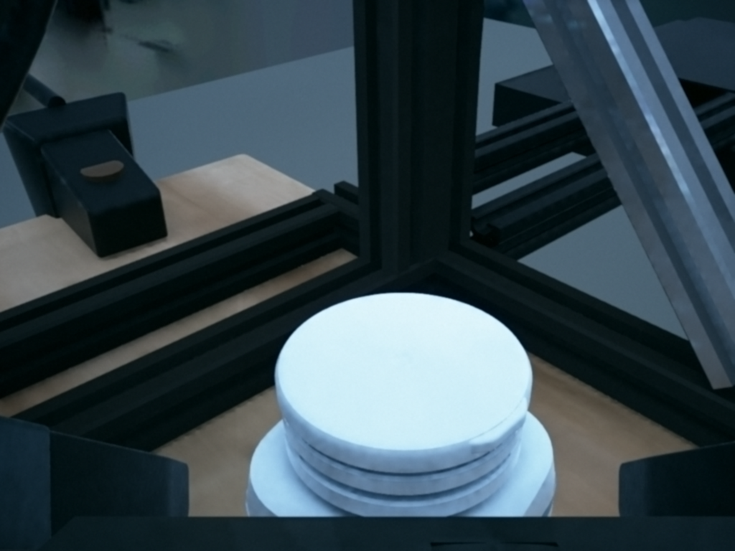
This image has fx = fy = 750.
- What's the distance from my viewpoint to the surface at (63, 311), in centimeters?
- 24.9 centimeters.
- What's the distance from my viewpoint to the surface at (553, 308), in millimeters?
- 244 millimeters.
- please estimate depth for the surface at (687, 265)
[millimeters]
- 203 millimeters.
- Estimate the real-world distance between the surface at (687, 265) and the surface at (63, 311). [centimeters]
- 19.3 centimeters.
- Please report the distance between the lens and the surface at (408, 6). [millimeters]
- 220 millimeters.
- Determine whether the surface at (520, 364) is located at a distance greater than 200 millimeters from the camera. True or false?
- False.
